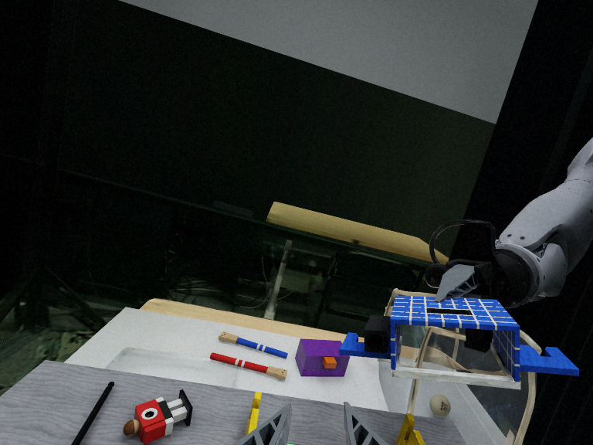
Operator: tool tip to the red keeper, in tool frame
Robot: left: 14.5 cm / down: 9.8 cm / forward: 12.4 cm
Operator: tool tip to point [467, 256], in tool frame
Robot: right: 15.4 cm / up: 2.8 cm / forward: 22.4 cm
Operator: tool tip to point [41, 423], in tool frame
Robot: left: 23.3 cm / down: 9.0 cm / forward: 11.8 cm
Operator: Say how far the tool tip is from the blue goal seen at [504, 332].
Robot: 18.4 cm
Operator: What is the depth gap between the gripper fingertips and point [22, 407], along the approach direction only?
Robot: 12.7 cm
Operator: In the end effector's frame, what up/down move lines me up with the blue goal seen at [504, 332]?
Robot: down: 1.2 cm
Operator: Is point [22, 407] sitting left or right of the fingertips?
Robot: left
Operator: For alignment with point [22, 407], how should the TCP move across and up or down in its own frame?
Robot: left: 25.7 cm / down: 8.2 cm
